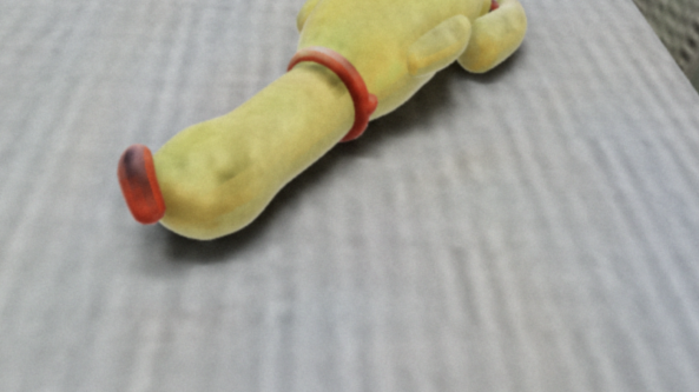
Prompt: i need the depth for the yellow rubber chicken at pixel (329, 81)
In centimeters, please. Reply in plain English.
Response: Roughly 15.3 centimeters from the viewpoint.

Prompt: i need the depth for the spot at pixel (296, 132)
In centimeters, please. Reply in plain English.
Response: Roughly 14.3 centimeters from the viewpoint.

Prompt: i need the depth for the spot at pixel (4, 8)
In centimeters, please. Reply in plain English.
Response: Roughly 20.1 centimeters from the viewpoint.

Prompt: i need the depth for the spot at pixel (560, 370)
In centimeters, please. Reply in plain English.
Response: Roughly 12.7 centimeters from the viewpoint.

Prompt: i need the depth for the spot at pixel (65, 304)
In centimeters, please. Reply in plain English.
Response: Roughly 12.8 centimeters from the viewpoint.

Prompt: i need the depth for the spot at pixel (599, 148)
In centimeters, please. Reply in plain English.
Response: Roughly 17.8 centimeters from the viewpoint.

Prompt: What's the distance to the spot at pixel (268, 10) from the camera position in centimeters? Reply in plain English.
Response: 21.6 centimeters.

